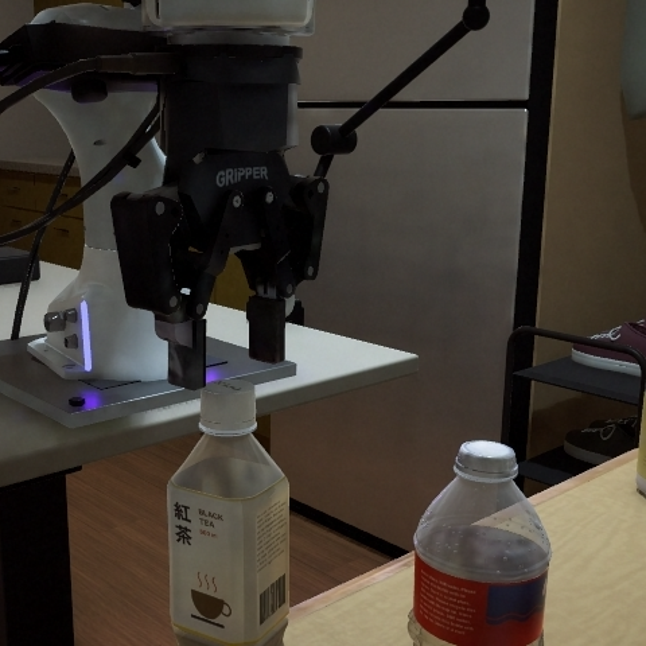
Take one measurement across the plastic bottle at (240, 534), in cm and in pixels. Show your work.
True size ~ 6.9 cm
Edges: (168, 534), (289, 534)
Apparent size = 289 - 168 = 121 px
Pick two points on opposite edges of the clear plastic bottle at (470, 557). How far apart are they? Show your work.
True size ~ 6.4 cm
Edges: (414, 554), (548, 563)
Apparent size = sqrt((548 - 414)**2 + (563 - 554)**2) = 134 px
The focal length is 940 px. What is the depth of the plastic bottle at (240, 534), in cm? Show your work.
Depth = focal length * true size / apparent size = 940 * 6.9 / 121 = 53.6 cm
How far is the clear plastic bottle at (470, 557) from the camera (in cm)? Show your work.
Depth = focal length * true size / apparent size = 940 * 6.4 / 134 = 44.9 cm
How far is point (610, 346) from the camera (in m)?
1.768
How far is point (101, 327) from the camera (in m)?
1.003
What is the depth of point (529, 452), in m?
2.132
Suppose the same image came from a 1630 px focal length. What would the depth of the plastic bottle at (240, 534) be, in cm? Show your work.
Depth = focal length * true size / apparent size = 1630 * 6.9 / 121 = 93.0 cm
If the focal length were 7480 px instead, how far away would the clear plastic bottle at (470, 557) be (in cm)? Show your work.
Depth = focal length * true size / apparent size = 7480 * 6.4 / 134 = 357.3 cm
